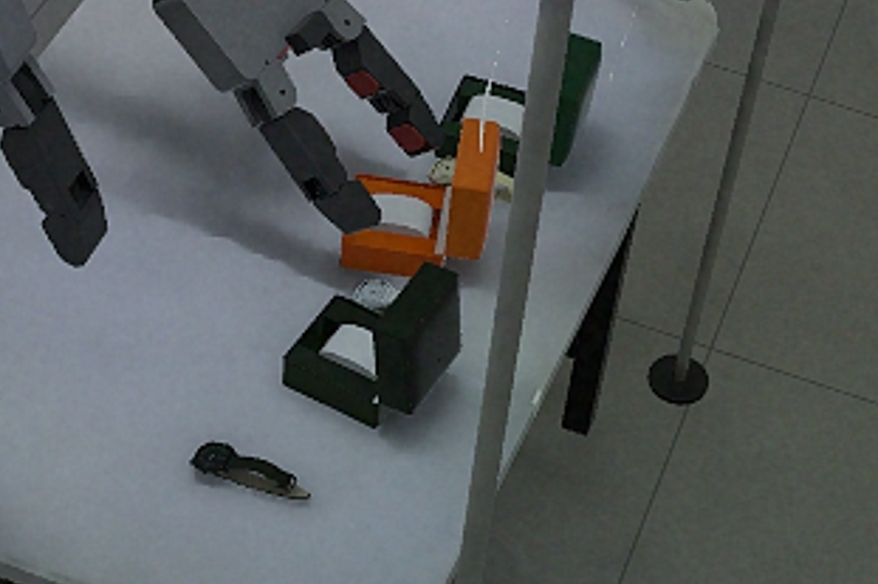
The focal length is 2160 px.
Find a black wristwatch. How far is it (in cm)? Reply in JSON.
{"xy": [278, 478], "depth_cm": 198.4}
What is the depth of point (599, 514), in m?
2.958
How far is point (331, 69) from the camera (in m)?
2.387
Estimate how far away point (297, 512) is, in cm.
199.2
